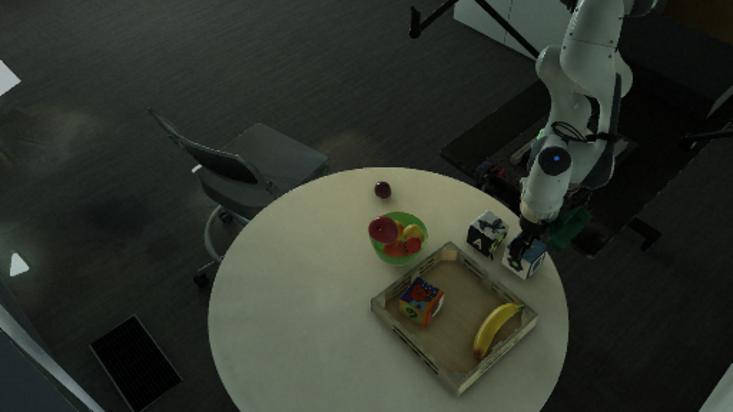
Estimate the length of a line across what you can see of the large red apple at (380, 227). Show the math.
Actual size ~ 7.7 cm
Edge pixels: (373, 220), (394, 241)
Size in the image = sqrt((394 - 373)**2 + (241 - 220)**2) = 30 px
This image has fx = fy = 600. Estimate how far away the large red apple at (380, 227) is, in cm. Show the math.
Distance from the camera = focal length * actual size / size in the image = 600 * 7.7 / 30 = 154.0 cm
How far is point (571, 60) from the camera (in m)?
1.28
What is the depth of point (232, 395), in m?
1.38
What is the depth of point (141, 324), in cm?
270.5
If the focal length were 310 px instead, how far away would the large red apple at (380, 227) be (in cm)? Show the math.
Distance from the camera = focal length * actual size / size in the image = 310 * 7.7 / 30 = 79.6 cm
